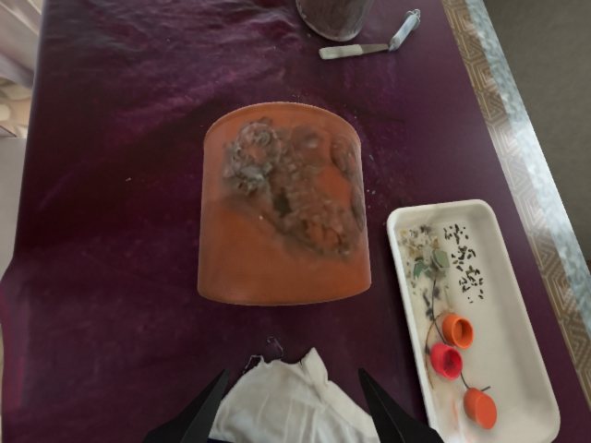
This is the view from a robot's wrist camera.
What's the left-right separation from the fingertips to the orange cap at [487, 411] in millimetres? Right: 214 mm.
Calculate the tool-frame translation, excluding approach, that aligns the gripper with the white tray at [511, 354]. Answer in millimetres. Right: 285 mm / down: 97 mm.
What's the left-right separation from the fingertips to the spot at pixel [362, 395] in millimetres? Right: 70 mm.
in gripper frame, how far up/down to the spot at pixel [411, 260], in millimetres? Up: 29 mm.
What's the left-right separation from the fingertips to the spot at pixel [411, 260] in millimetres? Right: 147 mm.
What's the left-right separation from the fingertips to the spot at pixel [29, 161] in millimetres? Left: 231 mm.
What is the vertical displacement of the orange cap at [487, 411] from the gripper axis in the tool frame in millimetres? Down: 133 mm.
